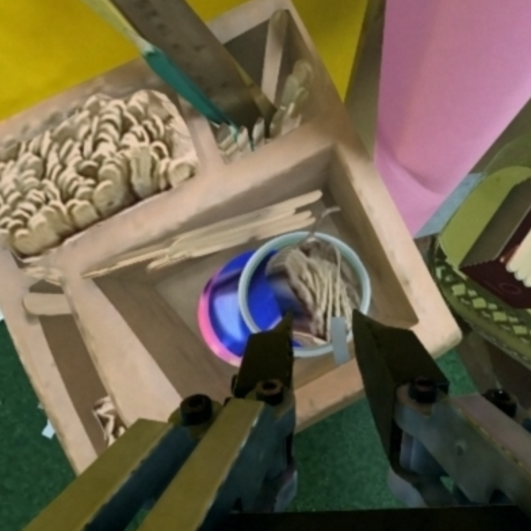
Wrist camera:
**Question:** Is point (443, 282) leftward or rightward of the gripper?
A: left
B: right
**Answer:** B: right

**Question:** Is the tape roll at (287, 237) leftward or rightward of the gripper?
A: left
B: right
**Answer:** A: left

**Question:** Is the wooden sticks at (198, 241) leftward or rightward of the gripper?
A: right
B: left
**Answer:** B: left

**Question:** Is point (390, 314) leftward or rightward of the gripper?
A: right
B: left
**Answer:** A: right

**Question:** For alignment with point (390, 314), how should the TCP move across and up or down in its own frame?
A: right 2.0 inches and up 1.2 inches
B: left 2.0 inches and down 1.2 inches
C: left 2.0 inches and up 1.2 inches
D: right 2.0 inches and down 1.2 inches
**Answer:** D: right 2.0 inches and down 1.2 inches

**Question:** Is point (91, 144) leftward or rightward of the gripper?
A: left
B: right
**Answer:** A: left

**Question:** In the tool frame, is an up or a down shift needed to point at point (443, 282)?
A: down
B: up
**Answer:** A: down

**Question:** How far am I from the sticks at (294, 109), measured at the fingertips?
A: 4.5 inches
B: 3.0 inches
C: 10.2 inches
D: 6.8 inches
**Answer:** A: 4.5 inches

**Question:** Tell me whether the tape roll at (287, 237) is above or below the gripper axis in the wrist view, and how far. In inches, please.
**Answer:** up 0.5 inches

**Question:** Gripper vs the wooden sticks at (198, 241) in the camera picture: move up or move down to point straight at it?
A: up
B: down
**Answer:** A: up

